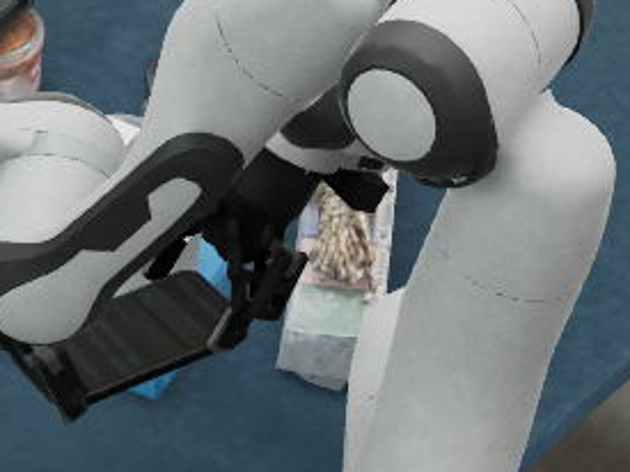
From where the picture was taken, the surface at x=115, y=140 is about 13 feet away.
From where the picture was taken, the surface at x=534, y=156 is about 12 feet away.
From where the picture was taken, the surface at x=441, y=237 is about 12 feet away.
From where the picture was taken, the surface at x=24, y=28 is about 15 feet away.
From where the picture was taken, the surface at x=365, y=88 is about 12 feet away.
From where the picture was taken, the surface at x=507, y=450 is about 13 feet away.
The surface at x=276, y=104 lies at roughly 13 feet from the camera.
Straight-line distance, the surface at x=24, y=28 to the surface at x=534, y=156: 3 feet.
